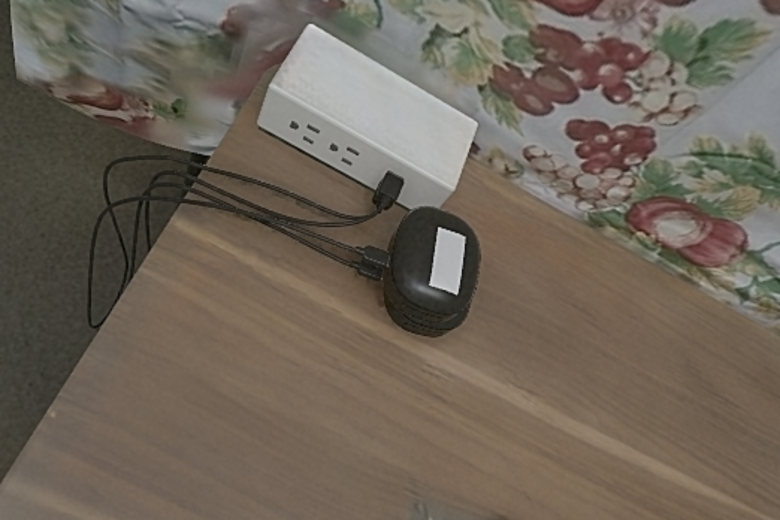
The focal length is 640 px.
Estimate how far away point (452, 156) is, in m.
0.443
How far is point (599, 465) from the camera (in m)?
0.451
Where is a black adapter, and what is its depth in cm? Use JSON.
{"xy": [434, 238], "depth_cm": 39.8}
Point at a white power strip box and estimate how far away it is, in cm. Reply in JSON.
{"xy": [311, 109], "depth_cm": 41.3}
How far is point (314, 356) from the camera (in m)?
0.400
